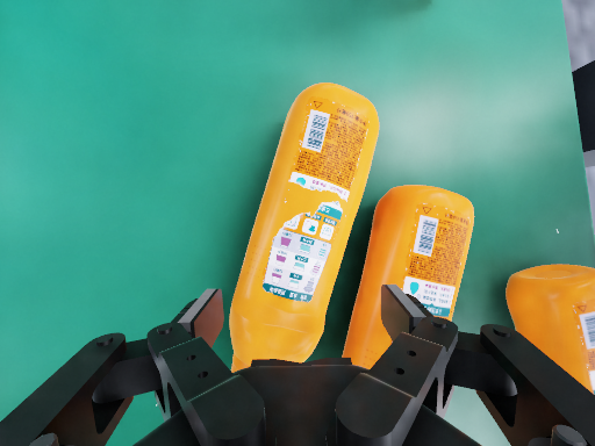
Operator: Along the approach vector, what's the offset from the TCP to the orange bottle at pixel (274, 271)? Give it in cm.
Robot: about 6.0 cm
Operator: Please find the distance between the point at (399, 36) and the gripper's fingertips. Give it in cm.
Robot: about 33.3 cm
Operator: I'm teleoperating. How do I nudge the gripper in its own frame to get to the point at (56, 309)? Give it in cm.
Robot: left by 21.7 cm, down by 4.7 cm and forward by 7.8 cm
